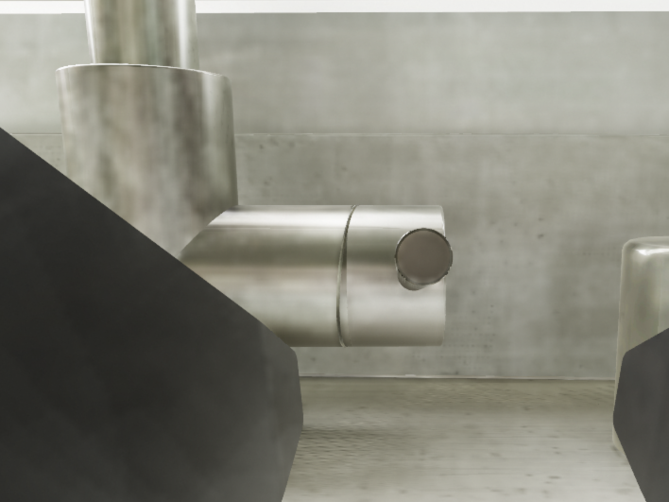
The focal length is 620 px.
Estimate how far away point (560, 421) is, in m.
0.224
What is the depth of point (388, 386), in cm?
25.9
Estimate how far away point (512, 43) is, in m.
0.244
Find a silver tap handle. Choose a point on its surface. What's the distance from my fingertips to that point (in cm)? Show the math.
Where the fingertips would meet: at (458, 384), depth ~ 8.3 cm
Silver tap handle: at (386, 280), depth ~ 17.4 cm
Forward = object depth - fingertip depth = 17.4 - 8.3 = 9.1 cm
Right of the fingertips ~ -1.5 cm
Down from the fingertips ~ -1.6 cm
Total distance = sqrt(forward**2 + right**2 + down**2) = sqrt(9.1**2 + (-1.5)**2 + (-1.6)**2) = 9.4 cm
